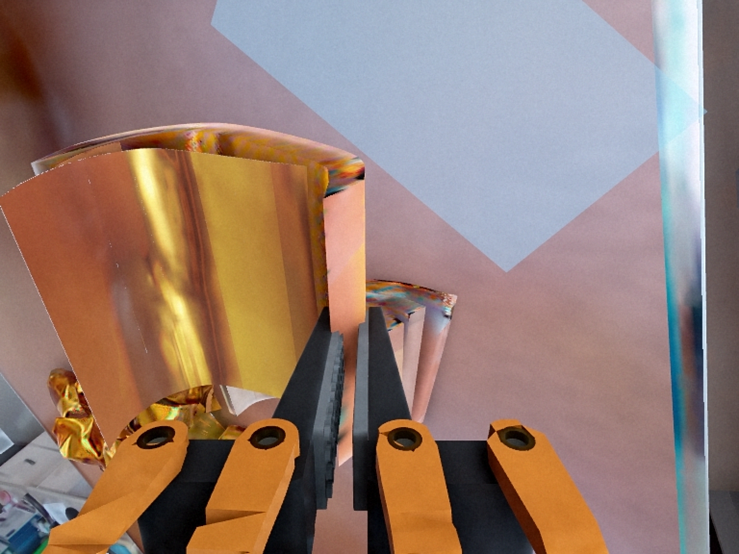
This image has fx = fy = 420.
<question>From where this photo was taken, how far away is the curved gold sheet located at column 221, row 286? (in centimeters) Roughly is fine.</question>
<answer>16</answer>
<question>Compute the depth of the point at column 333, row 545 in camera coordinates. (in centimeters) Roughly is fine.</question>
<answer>46</answer>
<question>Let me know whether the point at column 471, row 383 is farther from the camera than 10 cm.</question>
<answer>yes</answer>
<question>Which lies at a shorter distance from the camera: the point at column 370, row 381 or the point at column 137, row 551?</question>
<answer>point at column 370, row 381</answer>
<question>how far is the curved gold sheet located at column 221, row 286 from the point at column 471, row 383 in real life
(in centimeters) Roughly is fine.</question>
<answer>18</answer>
